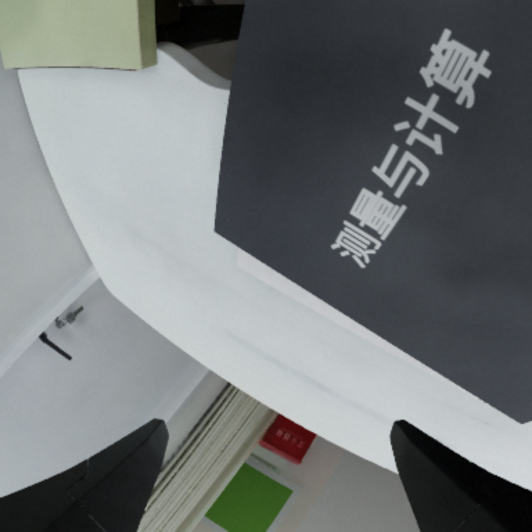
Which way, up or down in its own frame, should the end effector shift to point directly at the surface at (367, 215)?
Up
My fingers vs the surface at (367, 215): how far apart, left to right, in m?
Right: 0.04m
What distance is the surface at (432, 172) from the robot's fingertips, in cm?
11cm
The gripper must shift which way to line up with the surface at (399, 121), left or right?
Right
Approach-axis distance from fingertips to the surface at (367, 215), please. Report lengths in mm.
49mm
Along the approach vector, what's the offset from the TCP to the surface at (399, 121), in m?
0.03m
